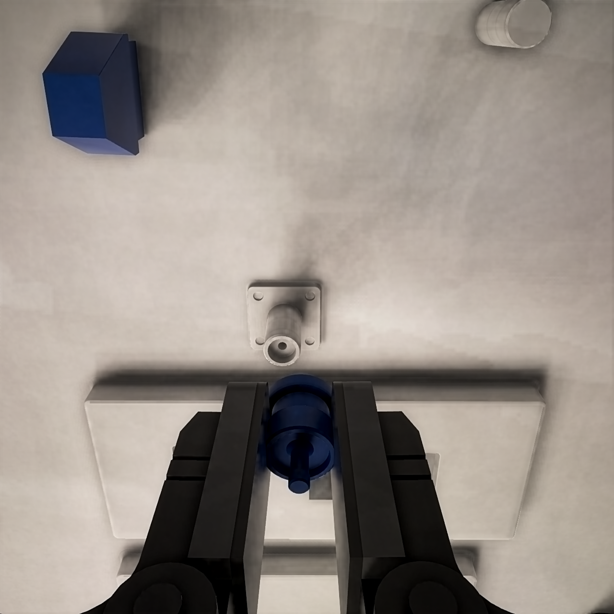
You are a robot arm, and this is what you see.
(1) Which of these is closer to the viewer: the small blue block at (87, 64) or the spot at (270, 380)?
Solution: That would be the small blue block at (87, 64).
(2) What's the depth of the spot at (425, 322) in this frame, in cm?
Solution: The depth is 14 centimeters.
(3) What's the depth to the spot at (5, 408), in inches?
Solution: Roughly 6 inches.
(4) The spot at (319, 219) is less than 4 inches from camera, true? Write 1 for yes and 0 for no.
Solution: 0
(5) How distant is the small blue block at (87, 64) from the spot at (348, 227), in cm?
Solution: Roughly 6 centimeters in a straight line.
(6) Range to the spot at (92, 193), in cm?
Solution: The camera is 12 centimeters from the spot at (92, 193).
